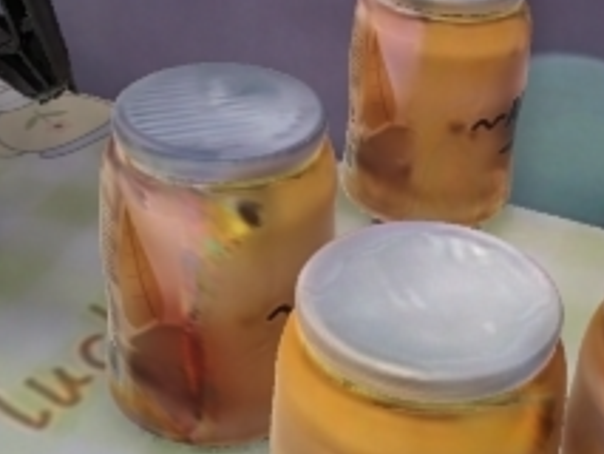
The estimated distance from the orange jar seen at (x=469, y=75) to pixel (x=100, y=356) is 14.9 cm.
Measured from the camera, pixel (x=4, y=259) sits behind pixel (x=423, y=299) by 16.4 cm.
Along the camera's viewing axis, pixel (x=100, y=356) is 37.7 cm out.
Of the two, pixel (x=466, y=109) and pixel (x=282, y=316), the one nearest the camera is pixel (x=282, y=316).
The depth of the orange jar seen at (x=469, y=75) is 40.1 cm.
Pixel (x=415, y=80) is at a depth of 40.4 cm.
